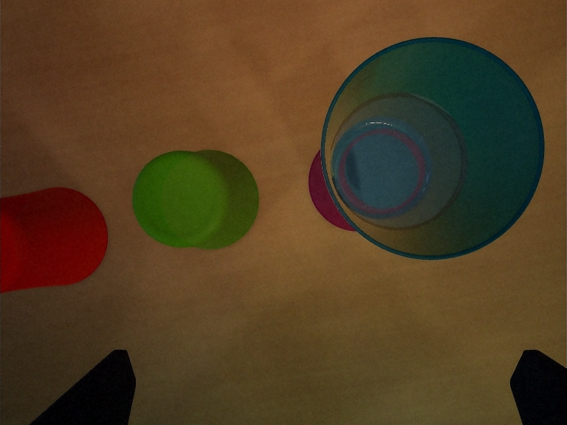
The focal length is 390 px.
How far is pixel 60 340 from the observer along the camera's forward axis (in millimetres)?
311

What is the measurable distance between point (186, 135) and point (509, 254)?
26.4 cm

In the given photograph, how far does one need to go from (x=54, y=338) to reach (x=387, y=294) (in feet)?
0.867

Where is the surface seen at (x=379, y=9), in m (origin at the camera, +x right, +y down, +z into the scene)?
(0.073, -0.154, 0.299)

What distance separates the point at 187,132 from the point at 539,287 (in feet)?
0.967

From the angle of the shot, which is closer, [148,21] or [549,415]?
[549,415]

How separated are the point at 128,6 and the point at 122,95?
0.224 feet

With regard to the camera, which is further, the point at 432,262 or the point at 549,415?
the point at 432,262

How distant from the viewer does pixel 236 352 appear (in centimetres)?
30.9

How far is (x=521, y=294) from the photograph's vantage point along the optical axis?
0.303m

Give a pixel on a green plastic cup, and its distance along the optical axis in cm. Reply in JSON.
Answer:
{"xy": [221, 193], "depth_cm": 22.1}

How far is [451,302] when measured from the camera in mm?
304

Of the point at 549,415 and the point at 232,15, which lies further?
the point at 232,15

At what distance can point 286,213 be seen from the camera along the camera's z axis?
30.5cm

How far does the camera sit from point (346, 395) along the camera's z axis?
308mm

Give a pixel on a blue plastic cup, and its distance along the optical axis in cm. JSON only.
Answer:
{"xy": [470, 141], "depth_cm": 17.5}

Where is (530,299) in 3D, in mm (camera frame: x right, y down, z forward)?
(189, 67, 303)

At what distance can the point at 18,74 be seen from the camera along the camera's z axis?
30.6cm

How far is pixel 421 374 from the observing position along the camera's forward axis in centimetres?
30.6
